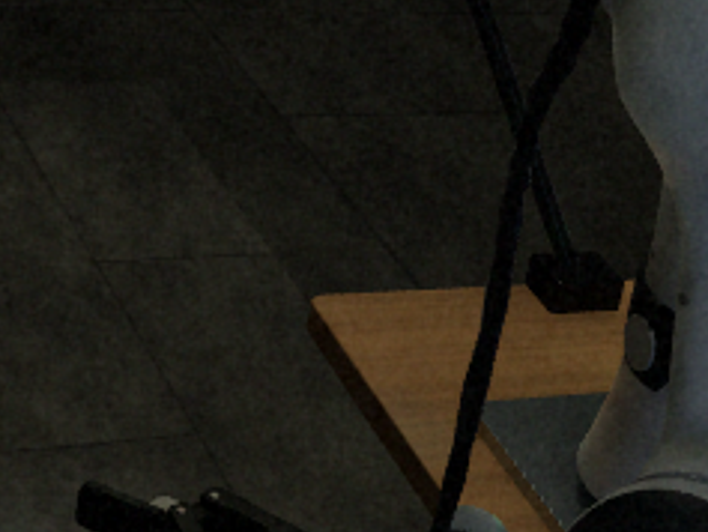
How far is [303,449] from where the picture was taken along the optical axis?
2836mm

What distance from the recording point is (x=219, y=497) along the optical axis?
950 millimetres

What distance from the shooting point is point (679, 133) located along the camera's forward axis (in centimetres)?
79.0

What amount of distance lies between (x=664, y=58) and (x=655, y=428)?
527mm

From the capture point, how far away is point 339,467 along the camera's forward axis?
9.221 ft

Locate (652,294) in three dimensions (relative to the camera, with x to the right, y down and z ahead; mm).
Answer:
(176, 17, 1247)

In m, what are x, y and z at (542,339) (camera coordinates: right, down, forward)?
(0.135, 0.053, 1.525)

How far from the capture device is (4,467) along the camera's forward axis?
269.8 cm

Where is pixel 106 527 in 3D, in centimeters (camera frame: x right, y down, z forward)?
(-10.9, 11.6, 95.2)

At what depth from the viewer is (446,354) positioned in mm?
1484

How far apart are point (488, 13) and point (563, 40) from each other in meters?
0.755

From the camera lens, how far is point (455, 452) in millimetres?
820

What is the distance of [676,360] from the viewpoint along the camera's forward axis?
89.4cm

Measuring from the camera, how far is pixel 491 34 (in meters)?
1.536
